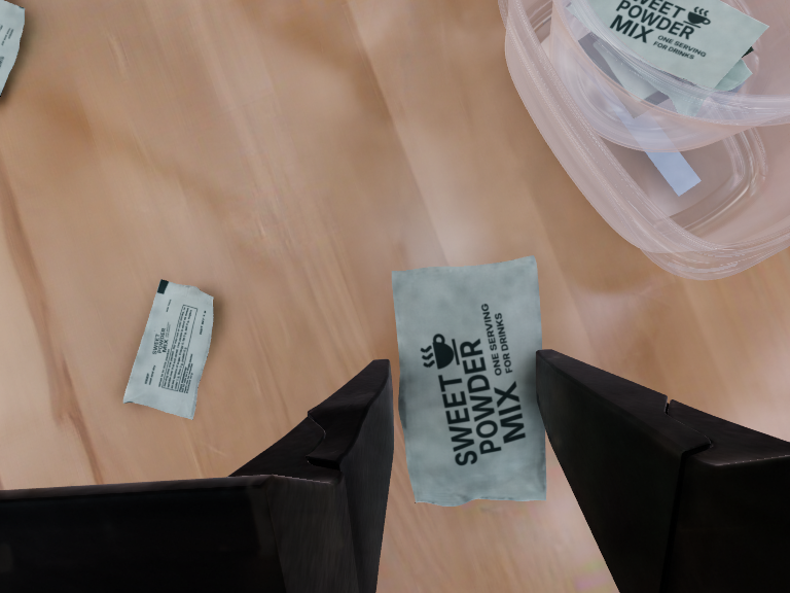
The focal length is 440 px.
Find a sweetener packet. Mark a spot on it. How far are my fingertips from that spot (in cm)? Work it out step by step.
Where the fingertips would meet: pixel (467, 375), depth ≈ 10.8 cm
Sweetener packet: pixel (473, 419), depth ≈ 10.3 cm
Forward = object depth − fingertip depth = 10.3 − 10.8 = -0.5 cm
Right of the fingertips ≈ 0.1 cm
Down from the fingertips ≈ 0.9 cm
Total distance = √(forward² + right² + down²) = √((-0.5)² + 0.1² + 0.9²) = 1.0 cm
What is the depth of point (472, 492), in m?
0.11
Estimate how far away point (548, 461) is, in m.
0.20
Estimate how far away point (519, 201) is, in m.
0.20
